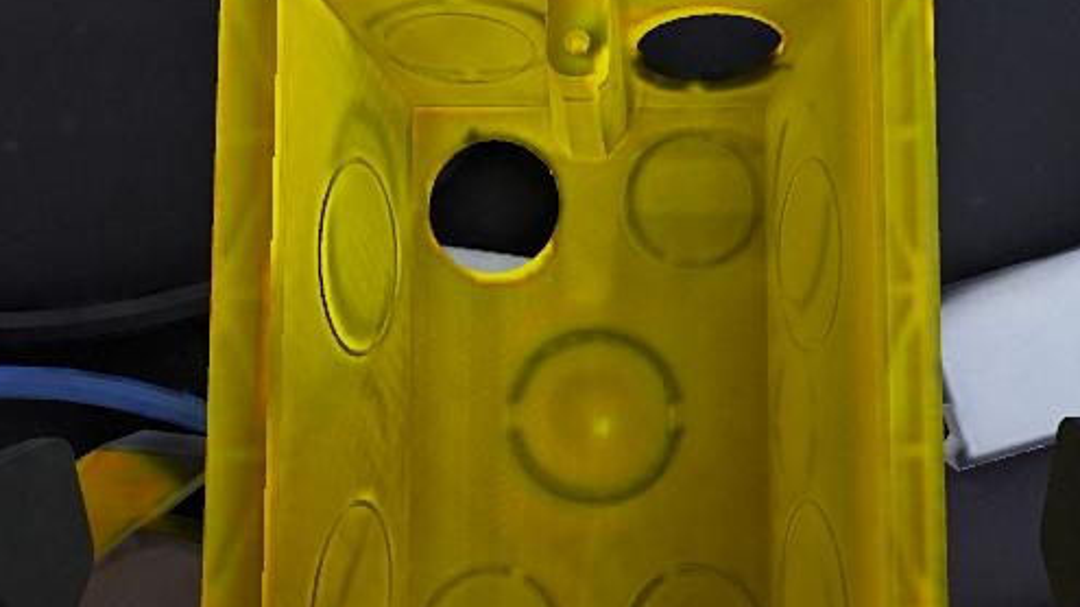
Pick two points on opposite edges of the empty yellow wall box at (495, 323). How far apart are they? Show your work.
Physical span ~ 7.5 cm
Endpoints: (209, 323), (940, 323)
Apparent span = 940 - 209 = 731 px
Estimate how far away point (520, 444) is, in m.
0.162
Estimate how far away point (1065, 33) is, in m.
0.173
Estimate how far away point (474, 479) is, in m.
0.162
